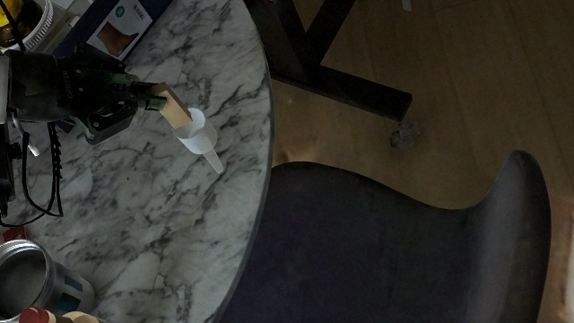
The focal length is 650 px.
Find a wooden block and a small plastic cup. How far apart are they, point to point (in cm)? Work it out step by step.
Wooden block: at (177, 119), depth: about 80.3 cm
Small plastic cup: at (200, 134), depth: about 82.9 cm
Difference in the image plane: about 3.0 cm
Depth difference = 82.9 - 80.3 = 2.6 cm
Distance = sqrt(difference in the image plane^2 + depth difference^2) = sqrt(3.0^2 + 2.6^2) = 4.0 cm
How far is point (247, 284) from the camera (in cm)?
108.1
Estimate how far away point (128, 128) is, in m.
0.923
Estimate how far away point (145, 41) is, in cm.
98.6
